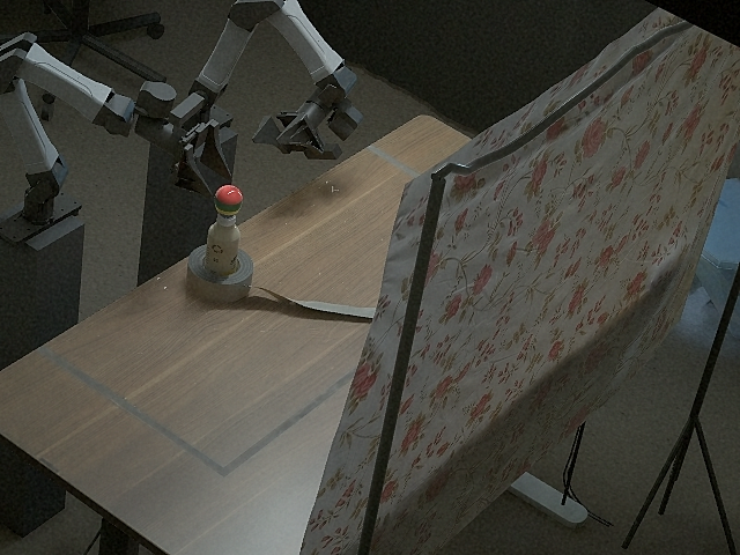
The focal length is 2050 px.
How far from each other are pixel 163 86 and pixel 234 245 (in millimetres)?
354

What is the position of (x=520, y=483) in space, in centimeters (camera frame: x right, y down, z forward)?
(37.9, 51.8, 513.8)

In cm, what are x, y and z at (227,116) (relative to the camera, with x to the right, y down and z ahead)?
(-32.8, -37.1, 470.9)

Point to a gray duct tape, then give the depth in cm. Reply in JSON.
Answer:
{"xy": [227, 286], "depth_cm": 418.3}

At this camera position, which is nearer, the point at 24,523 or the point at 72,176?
the point at 24,523

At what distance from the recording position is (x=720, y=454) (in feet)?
17.643

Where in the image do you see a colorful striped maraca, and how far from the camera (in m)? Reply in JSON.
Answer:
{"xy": [226, 201], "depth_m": 4.101}

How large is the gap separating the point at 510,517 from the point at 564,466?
254 mm

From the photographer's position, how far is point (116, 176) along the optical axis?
5.943 metres

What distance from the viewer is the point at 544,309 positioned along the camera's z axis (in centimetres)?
398.6

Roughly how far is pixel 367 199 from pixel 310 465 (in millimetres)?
871

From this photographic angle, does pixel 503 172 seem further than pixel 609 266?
No

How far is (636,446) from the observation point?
5.355 m

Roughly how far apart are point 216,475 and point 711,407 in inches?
82.12

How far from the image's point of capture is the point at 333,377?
4081mm

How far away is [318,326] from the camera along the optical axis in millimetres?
4197

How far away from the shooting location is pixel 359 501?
11.916 feet

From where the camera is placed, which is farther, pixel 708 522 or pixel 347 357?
pixel 708 522

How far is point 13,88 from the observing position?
13.460ft
